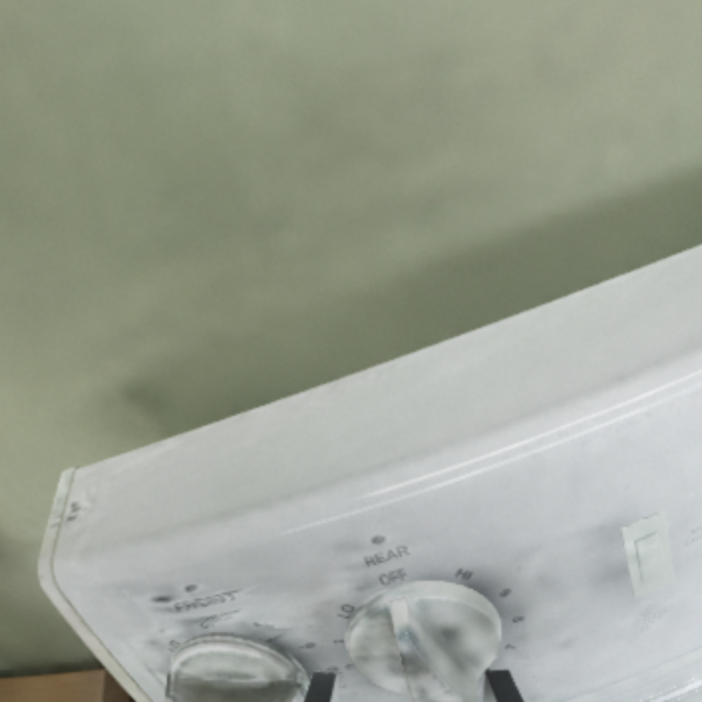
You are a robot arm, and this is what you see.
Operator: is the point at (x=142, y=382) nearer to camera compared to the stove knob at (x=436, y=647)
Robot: no
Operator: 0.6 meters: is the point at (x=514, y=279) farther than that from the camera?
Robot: no
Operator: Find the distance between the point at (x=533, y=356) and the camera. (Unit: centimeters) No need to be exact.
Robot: ~18 centimeters
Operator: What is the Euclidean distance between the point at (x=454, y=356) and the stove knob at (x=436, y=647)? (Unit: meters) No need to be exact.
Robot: ~0.10 meters
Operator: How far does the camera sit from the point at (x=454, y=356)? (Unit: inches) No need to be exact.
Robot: ~8 inches
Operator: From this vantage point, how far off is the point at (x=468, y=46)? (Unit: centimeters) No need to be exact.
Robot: ~22 centimeters
